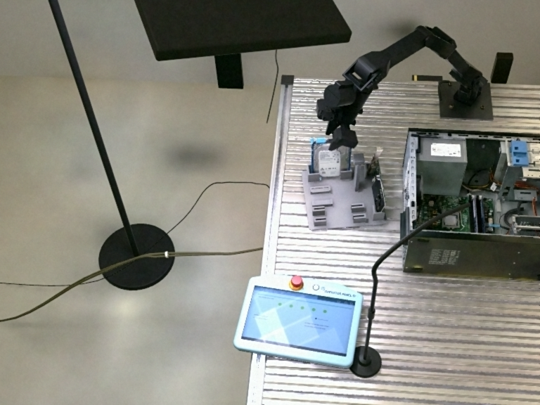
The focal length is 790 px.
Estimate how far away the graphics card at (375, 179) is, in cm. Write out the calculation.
Actual span ≈ 16.8 cm
Endpoints: (374, 154), (378, 212)
Apparent span = √((378 - 374)² + (212 - 154)²) = 58 px
Depth = focal length × actual span / apparent span = 790 × 16.8 / 58 = 228.8 cm
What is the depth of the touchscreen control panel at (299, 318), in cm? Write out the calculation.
Actual span ≈ 29.9 cm
Endpoints: (241, 308), (358, 329)
Apparent span = √((358 - 241)² + (329 - 308)²) = 119 px
Depth = focal length × actual span / apparent span = 790 × 29.9 / 119 = 198.5 cm
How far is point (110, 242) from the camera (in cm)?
311.5
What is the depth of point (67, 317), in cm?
295.1
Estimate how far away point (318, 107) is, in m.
2.06
